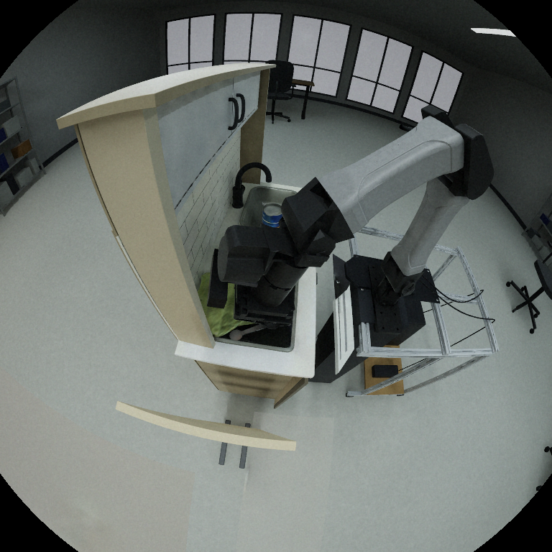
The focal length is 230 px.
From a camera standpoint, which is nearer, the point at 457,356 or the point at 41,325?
the point at 457,356

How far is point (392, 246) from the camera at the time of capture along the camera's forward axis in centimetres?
171.7

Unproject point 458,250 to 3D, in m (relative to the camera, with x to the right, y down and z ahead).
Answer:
(0.753, -0.105, 0.758)

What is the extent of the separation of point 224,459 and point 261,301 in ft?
2.897

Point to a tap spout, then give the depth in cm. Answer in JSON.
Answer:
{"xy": [267, 170], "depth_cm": 63.4}

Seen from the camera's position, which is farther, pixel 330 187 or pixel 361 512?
pixel 361 512

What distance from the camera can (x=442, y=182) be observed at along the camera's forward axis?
0.264 meters

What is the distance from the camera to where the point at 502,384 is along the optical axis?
1019 mm

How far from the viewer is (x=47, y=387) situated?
773 millimetres

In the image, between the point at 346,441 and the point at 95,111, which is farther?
the point at 346,441

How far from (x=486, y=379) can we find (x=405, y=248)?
1.621 meters

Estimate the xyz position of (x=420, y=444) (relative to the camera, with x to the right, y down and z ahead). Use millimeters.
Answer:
(764, 893, 844)

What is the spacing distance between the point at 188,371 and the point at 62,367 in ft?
2.676

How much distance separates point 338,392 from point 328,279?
0.687 meters

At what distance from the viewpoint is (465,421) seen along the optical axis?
2.936 ft

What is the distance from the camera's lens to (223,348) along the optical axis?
0.443m

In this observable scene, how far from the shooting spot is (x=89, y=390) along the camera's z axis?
2.773ft

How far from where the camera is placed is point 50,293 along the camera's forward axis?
112.2cm
